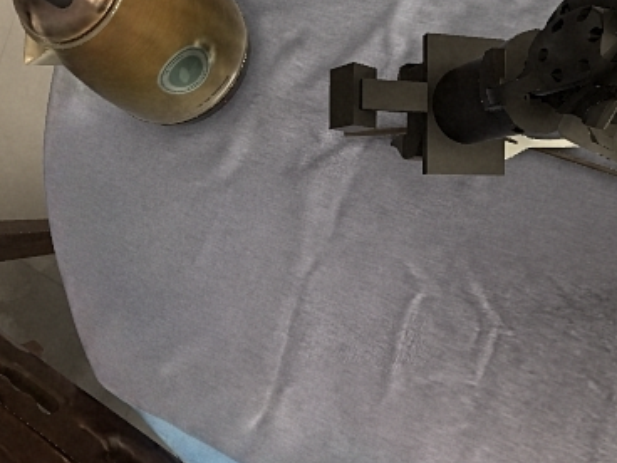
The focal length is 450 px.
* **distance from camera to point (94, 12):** 28.9 centimeters
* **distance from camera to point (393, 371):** 47.0 centimeters
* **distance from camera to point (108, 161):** 51.3 centimeters
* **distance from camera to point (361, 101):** 30.3 centimeters
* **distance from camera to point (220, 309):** 49.8 centimeters
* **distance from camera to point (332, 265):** 47.5 centimeters
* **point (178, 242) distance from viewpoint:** 50.2 centimeters
